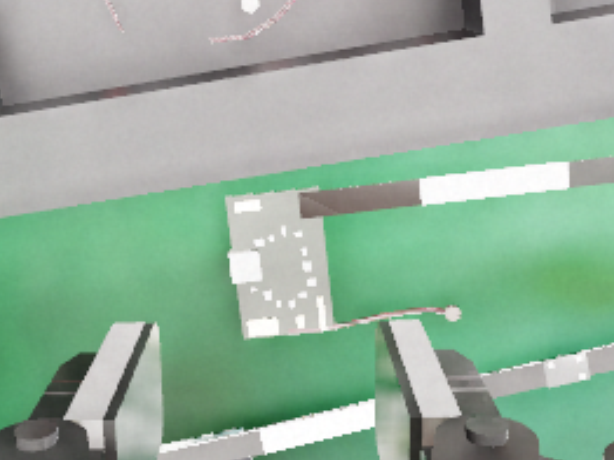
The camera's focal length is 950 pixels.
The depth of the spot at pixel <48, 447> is 11.1 centimeters.
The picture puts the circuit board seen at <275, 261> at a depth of 22.7 centimeters.
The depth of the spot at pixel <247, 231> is 22.4 centimeters.
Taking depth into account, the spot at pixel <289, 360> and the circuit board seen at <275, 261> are 2.7 centimeters apart.
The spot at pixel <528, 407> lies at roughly 24.1 centimeters from the camera.
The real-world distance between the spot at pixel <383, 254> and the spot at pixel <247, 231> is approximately 3.3 centimeters.
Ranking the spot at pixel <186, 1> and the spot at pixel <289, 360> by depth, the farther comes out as the spot at pixel <289, 360>.
